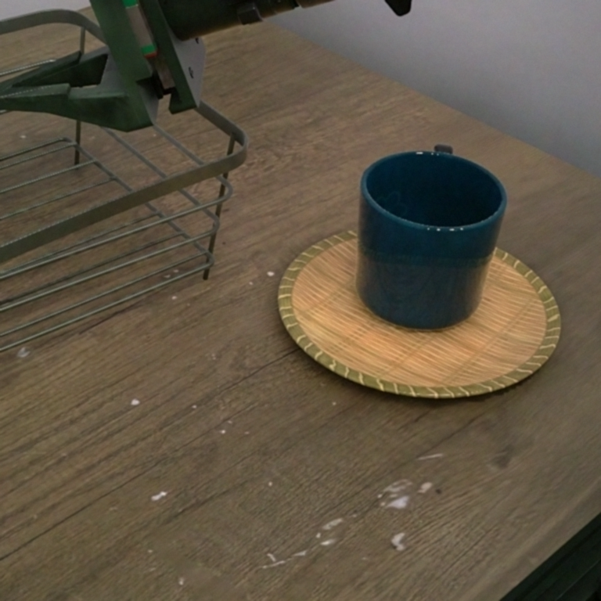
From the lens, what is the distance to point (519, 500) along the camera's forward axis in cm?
65.6

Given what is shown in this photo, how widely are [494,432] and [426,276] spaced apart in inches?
4.03

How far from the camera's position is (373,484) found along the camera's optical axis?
2.168ft

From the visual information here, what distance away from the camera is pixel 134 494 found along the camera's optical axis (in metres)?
0.648

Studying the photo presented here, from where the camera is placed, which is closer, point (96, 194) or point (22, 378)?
point (22, 378)

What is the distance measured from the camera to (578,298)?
0.808 meters

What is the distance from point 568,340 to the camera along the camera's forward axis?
77.0 cm

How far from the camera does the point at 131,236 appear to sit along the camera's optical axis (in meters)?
0.846

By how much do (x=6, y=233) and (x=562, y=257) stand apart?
1.293ft

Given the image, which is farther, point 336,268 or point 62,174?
point 62,174

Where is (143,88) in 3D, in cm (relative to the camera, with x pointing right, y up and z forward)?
(-7.1, 9.7, 54.2)

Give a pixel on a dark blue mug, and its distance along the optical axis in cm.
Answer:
(424, 275), 72.3 cm

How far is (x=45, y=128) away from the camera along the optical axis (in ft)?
3.164

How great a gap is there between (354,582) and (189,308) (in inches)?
9.64

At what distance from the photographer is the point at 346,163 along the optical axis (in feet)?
3.079

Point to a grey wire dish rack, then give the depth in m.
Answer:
(186,180), 0.701 m

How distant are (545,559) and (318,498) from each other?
125 mm

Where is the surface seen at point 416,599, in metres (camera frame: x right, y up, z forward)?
(0.058, -0.150, 0.598)
